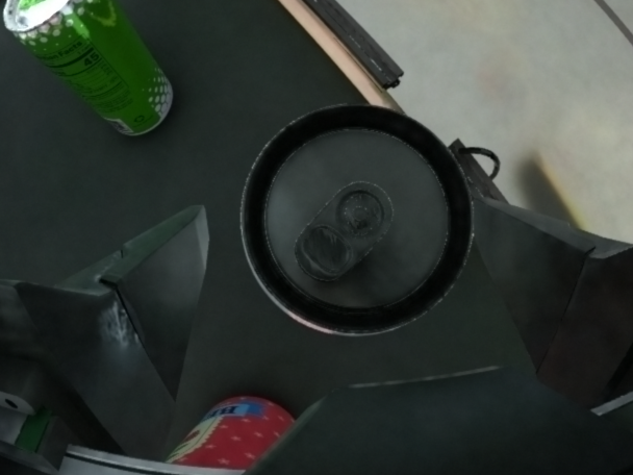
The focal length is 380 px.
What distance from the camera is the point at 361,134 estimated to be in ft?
0.298

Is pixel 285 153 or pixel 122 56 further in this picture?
pixel 122 56

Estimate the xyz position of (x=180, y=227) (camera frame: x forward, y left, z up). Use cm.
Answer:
(9.1, 3.4, 0.2)

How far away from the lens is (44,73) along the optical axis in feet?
0.844

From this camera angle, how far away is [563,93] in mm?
1149

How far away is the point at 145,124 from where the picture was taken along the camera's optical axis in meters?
0.233

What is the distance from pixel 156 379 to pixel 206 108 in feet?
0.720

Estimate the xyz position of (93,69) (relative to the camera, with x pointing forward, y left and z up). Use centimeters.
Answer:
(16.0, 11.7, 8.3)

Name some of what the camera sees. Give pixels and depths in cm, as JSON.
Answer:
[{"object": "green can", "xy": [93, 66], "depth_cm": 15.8}]

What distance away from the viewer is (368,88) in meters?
0.258

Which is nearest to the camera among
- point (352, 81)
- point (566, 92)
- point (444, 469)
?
point (444, 469)

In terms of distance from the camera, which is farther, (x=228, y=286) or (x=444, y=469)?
(x=228, y=286)

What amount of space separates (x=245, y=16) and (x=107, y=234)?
0.648ft

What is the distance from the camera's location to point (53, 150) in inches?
9.77

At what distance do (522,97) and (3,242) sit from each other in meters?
1.426

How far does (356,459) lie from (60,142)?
31.8 cm

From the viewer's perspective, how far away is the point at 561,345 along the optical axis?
0.074 metres

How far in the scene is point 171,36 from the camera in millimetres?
260
